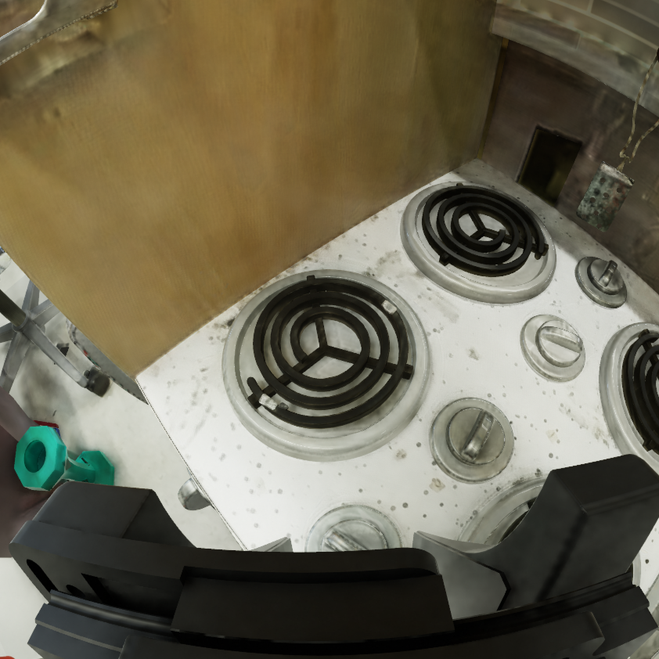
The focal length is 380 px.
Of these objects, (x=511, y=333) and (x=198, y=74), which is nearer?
(x=198, y=74)

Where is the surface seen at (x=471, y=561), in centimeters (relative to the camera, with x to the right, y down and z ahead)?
(3.4, 5.5, 7.5)

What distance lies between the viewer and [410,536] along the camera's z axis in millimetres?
185

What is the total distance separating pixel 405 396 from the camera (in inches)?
8.53

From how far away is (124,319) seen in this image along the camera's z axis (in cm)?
20.8

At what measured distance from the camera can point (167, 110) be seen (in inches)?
5.65

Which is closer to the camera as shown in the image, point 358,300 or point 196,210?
point 196,210

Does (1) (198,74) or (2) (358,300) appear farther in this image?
(2) (358,300)

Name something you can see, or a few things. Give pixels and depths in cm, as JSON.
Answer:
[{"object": "hob knob", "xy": [477, 434], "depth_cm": 19.3}, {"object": "green dumbbell-shaped stand", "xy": [36, 452], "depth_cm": 59.8}]

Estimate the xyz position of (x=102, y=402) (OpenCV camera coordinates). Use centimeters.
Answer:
(-58.0, 17.9, 84.6)

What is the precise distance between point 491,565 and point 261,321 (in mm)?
200

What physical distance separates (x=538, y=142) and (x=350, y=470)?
32.4 centimetres

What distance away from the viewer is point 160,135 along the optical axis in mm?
150

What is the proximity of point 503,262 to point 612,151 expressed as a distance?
14.4 cm

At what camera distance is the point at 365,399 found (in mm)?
223

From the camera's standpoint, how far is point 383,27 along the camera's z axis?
0.178 meters

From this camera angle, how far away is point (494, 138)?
328mm

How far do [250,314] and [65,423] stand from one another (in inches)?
35.19
